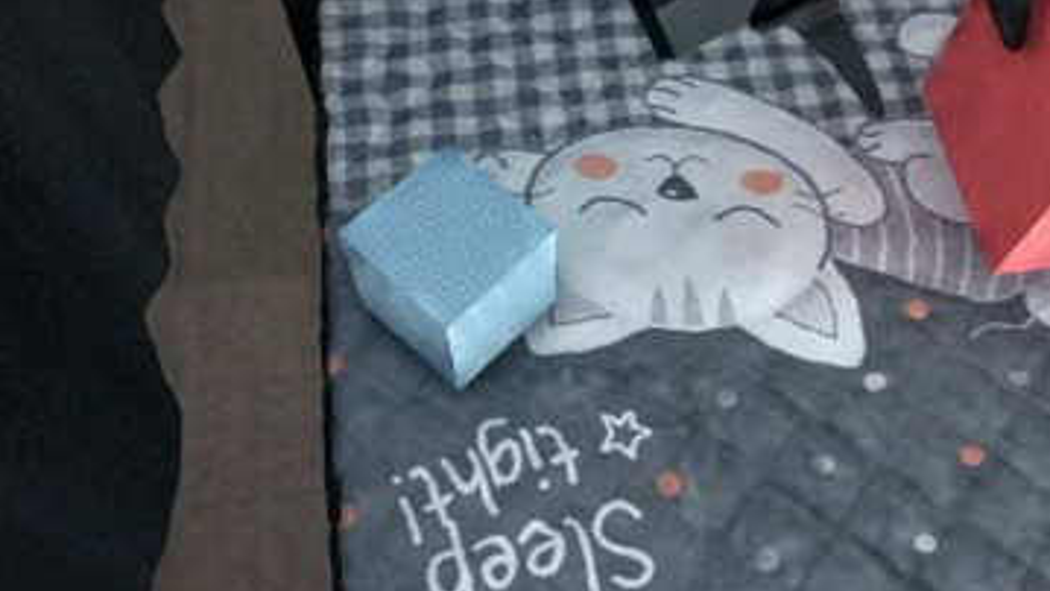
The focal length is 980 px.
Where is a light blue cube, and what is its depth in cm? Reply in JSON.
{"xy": [460, 288], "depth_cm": 36.3}
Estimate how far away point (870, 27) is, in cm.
50.4
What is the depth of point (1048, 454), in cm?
40.9
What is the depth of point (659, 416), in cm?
41.0
